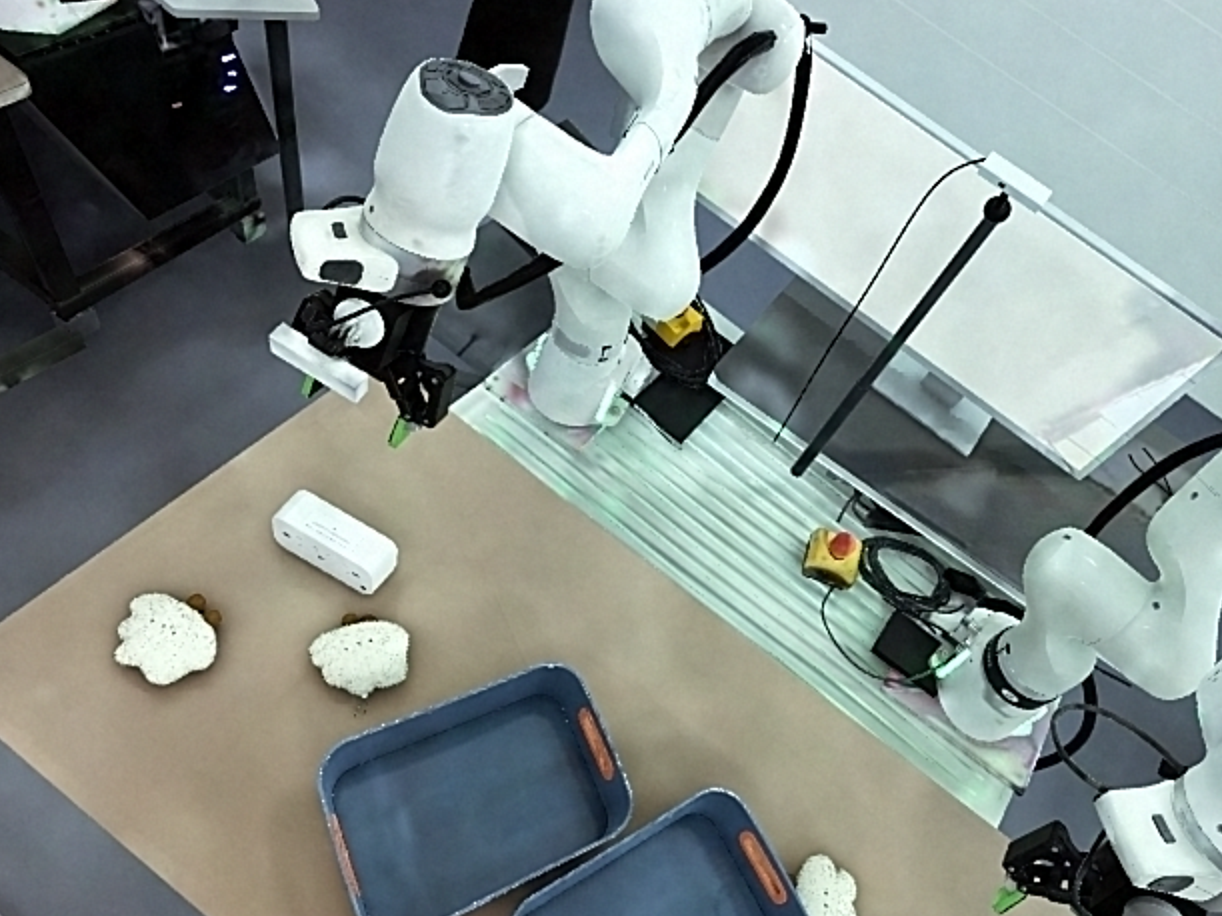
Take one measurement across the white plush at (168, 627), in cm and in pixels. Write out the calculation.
Physical span ≈ 9.6 cm
Edges: (168, 596), (168, 684)
Apparent span = 684 - 596 = 88 px
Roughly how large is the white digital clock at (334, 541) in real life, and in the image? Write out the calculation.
Physical span ≈ 14.0 cm
Edges: (280, 510), (389, 573)
Apparent span = √((389 - 280)² + (573 - 510)²) = 126 px
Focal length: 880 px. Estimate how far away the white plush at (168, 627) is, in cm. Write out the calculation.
Depth = focal length · physical span / apparent span = 880 · 9.6 / 88 = 96.0 cm
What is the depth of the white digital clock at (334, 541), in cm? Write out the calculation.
Depth = focal length · physical span / apparent span = 880 · 14.0 / 126 = 97.8 cm
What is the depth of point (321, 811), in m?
0.926
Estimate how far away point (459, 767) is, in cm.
97.9
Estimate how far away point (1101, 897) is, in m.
0.672
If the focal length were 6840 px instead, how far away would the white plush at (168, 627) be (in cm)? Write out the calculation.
Depth = focal length · physical span / apparent span = 6840 · 9.6 / 88 = 746.2 cm
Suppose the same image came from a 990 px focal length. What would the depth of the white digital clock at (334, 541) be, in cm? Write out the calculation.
Depth = focal length · physical span / apparent span = 990 · 14.0 / 126 = 110.0 cm
